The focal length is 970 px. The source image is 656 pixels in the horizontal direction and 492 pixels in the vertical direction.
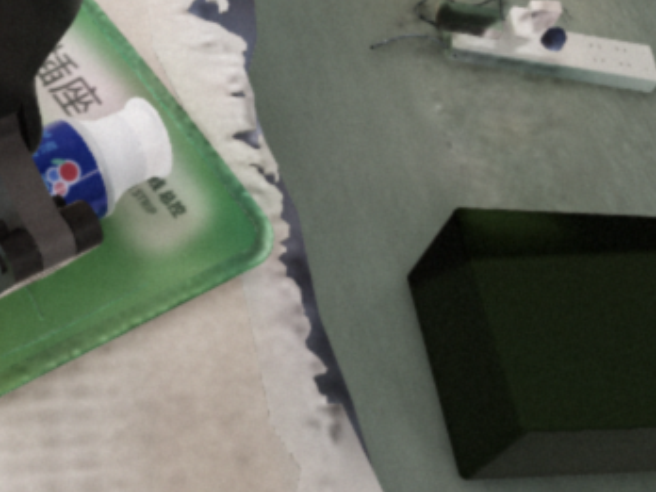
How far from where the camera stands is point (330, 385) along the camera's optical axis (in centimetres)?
35.0

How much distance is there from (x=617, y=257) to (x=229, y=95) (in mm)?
890

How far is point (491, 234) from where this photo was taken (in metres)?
1.170

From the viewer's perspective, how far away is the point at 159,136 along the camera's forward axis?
0.331m

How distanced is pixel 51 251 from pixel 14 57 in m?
0.045

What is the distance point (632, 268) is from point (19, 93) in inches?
42.74

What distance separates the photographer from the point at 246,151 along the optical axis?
1.294 ft

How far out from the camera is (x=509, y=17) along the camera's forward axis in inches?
62.73

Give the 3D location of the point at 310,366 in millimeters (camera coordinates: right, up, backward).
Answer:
(-7, -43, -349)

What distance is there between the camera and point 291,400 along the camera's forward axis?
339mm

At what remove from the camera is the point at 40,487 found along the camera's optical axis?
296 millimetres

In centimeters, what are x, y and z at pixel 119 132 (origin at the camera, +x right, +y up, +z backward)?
(-7.1, 3.9, -32.5)

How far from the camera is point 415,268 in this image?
1272 millimetres

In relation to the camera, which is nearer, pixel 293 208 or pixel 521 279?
pixel 293 208

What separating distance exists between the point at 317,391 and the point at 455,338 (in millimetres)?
843

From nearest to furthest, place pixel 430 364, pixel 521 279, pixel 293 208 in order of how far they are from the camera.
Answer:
pixel 293 208, pixel 521 279, pixel 430 364
